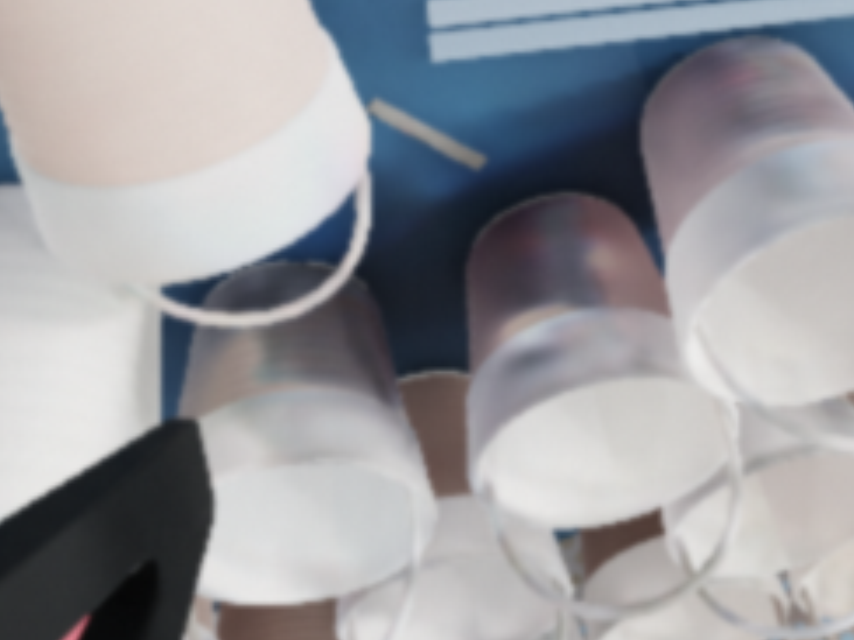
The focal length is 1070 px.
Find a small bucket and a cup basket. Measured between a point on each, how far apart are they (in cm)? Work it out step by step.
Small bucket: at (845, 288), depth ≈ 29.7 cm
Cup basket: at (124, 71), depth ≈ 19.1 cm
Offset across the image ≈ 16.4 cm
Depth offset = 29.7 − 19.1 = 10.6 cm
Distance = √(offset across the image² + depth offset²) = √(16.4² + 10.6²) = 19.5 cm
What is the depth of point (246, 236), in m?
0.214
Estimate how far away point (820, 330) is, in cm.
29.4
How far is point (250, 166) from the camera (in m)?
0.208
